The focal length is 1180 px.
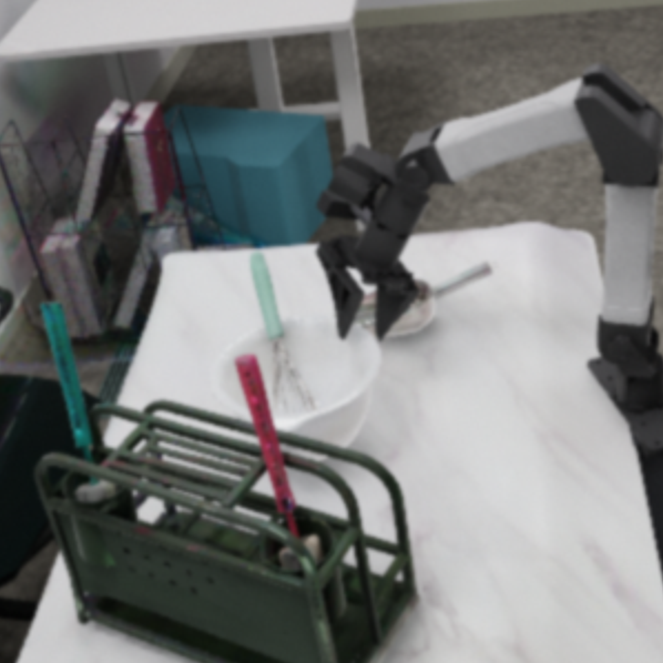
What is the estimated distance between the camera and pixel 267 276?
1.58m

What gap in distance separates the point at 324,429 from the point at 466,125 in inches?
15.98

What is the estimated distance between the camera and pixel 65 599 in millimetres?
1407

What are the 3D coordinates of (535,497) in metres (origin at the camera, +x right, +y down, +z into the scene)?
(0.247, 0.201, 1.437)

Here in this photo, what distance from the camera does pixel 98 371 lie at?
9.882ft

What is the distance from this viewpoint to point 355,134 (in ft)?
10.57

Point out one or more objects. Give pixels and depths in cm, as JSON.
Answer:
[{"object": "dark green utensil rack", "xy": [200, 613], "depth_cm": 124.4}, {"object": "whisk", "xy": [271, 309], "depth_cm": 157.1}]

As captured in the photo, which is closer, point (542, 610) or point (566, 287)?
point (542, 610)

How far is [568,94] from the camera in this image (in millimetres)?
1311

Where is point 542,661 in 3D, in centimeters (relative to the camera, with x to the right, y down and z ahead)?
(22.0, 34.4, 124.1)

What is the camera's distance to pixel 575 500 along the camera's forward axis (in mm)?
1424

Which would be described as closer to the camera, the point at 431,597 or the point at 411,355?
the point at 431,597

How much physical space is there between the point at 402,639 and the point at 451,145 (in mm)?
562

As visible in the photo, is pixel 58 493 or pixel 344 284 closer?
pixel 58 493

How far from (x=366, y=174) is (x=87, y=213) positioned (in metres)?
1.60

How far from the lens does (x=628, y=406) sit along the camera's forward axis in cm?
151.7

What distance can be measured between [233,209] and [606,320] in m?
2.04

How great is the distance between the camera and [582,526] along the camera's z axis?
1388 mm
